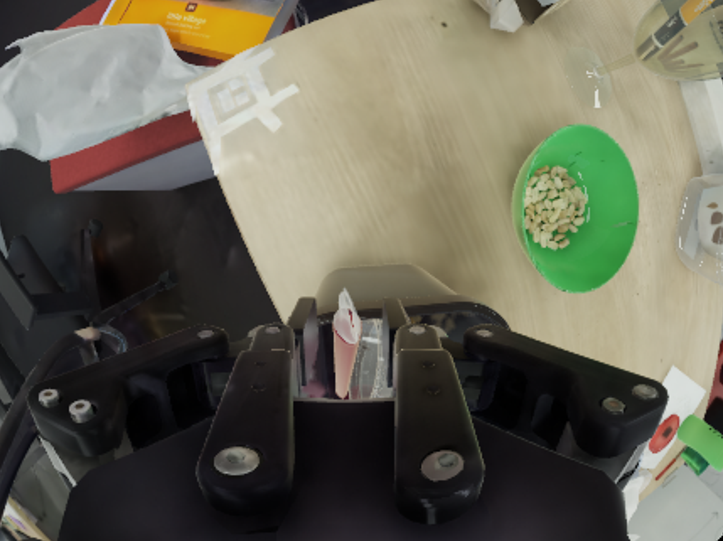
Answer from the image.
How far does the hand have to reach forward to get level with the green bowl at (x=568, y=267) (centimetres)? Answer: Approx. 15 cm.
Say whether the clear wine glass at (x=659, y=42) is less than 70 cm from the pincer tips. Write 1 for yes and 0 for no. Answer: 1
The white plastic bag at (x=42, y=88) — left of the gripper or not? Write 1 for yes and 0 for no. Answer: 1
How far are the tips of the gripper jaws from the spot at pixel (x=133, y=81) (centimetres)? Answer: approx 42 cm
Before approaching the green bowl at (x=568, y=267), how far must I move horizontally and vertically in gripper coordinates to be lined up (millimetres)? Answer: It's 232 mm right and 14 mm down.
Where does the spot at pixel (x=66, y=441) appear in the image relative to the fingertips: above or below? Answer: In the image, the spot at pixel (x=66, y=441) is below the fingertips.
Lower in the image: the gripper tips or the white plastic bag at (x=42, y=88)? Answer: In the image, the gripper tips appear lower than the white plastic bag at (x=42, y=88).
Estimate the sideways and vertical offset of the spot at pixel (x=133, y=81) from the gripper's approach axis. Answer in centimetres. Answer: It's 28 cm left and 22 cm up in the gripper's frame.
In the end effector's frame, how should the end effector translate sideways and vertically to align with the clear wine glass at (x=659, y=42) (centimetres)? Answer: Move 26 cm right and 19 cm up.
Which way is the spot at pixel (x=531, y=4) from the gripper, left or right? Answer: Hmm, right.
